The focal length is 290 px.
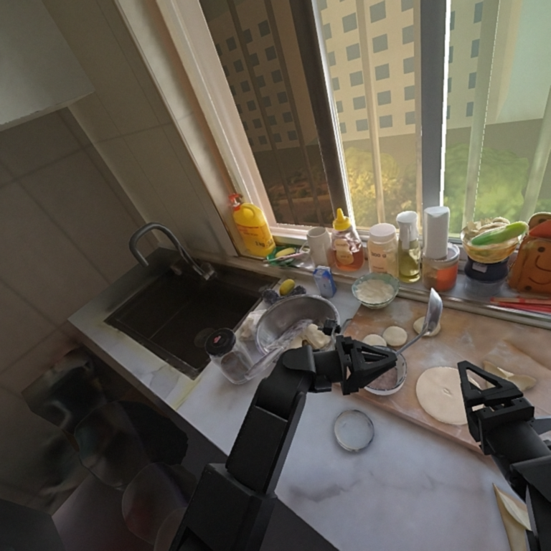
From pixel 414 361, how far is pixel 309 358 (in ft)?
1.07

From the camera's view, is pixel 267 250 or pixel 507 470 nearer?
pixel 507 470

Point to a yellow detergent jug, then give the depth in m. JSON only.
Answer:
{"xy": [252, 222], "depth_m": 1.087}

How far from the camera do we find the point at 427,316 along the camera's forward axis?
560mm

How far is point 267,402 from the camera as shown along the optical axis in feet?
1.56

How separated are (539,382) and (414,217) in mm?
432

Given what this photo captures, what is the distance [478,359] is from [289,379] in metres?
0.46

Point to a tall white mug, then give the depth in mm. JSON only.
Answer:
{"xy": [320, 241], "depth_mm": 952}

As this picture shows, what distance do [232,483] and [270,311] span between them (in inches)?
19.96

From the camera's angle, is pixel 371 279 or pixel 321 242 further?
pixel 321 242

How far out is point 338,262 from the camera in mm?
973

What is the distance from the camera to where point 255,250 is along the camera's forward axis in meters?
1.21

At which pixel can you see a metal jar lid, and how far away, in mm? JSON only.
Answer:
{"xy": [349, 427], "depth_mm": 640}

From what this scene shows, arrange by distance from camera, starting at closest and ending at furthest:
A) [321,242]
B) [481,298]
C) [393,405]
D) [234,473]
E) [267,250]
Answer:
1. [234,473]
2. [393,405]
3. [481,298]
4. [321,242]
5. [267,250]

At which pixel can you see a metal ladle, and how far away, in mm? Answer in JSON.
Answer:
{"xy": [432, 324], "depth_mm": 563}

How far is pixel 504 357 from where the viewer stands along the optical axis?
0.63m

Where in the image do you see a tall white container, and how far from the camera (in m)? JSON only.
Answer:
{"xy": [440, 234], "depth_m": 0.703}

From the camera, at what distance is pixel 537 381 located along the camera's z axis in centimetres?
57.7

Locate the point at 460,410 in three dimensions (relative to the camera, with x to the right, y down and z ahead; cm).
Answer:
(37.0, 26.9, 57.8)

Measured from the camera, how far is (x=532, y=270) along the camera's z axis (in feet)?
2.20

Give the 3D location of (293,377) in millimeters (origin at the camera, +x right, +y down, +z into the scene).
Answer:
(31, 173, 492)

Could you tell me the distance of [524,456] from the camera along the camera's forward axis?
347mm
